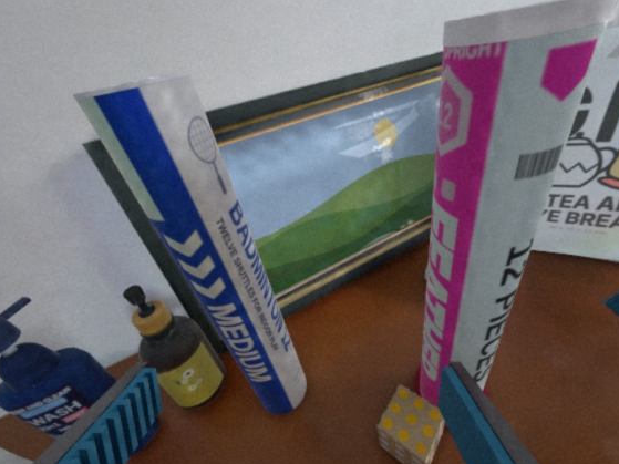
Input: Now determine: the patterned beige block at (405, 434) or the spot at (489, 57), which is farther from the camera?
Output: the patterned beige block at (405, 434)
Input: I want to know how far the spot at (223, 300) is from the camera. (Unit: m) No need to be exact.
Output: 0.25 meters
Input: How far into the scene is the blue pump bottle at (60, 374), counting from the camera (m)? No need to be exact.
Output: 0.29 meters
Input: At what distance from the camera does the spot at (267, 186) appear (m)? No need to be exact.
Output: 0.43 meters
Input: Find the distance between the brown pump bottle at (162, 331) and the camera. (Unit: m) No need to be exact.
Output: 0.34 meters
Input: From this vantage point, how far off is the spot at (404, 76) (m)? No need to be exact.
Output: 0.45 meters
Input: Tell me how far into the scene the spot at (396, 119) sits, measured from the camera. (Unit: m) No need to be exact.
Output: 0.49 meters
Input: Is the spot at (218, 135) or is the spot at (488, 40) the farther one from the camera?
Output: the spot at (218, 135)
